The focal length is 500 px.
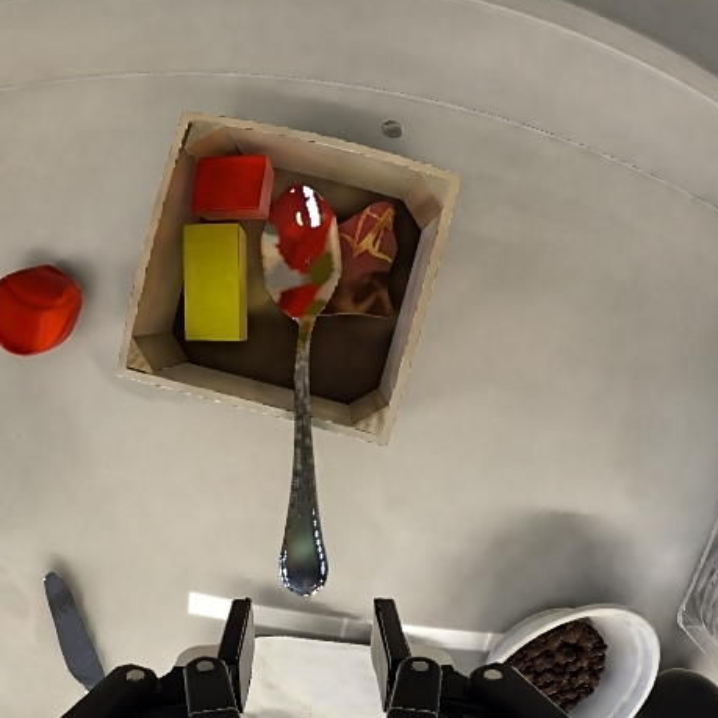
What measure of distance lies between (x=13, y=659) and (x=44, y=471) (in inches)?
7.27

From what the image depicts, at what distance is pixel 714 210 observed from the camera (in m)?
0.294

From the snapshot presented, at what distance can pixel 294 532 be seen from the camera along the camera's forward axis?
19.5cm

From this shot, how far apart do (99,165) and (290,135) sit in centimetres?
14.0

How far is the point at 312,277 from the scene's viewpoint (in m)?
0.259

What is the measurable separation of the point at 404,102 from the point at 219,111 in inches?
4.29

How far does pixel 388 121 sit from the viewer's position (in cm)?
27.5

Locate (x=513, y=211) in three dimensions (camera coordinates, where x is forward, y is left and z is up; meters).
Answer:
(0.285, -0.093, 0.091)

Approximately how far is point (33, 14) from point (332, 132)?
0.597ft

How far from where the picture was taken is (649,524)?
1.002 feet

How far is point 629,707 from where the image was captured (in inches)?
10.29

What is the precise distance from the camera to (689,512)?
0.308 metres

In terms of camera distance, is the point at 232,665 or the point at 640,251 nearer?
the point at 232,665

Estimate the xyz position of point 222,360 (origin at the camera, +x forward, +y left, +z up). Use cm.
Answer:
(27.5, 7.7, 0.0)

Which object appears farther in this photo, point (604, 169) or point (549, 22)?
point (604, 169)

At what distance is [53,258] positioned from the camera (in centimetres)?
26.8

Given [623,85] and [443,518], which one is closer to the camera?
[623,85]

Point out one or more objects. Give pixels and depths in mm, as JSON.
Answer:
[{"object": "spoon", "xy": [293, 244], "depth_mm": 268}, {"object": "yellow toy", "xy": [208, 252], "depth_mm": 241}]
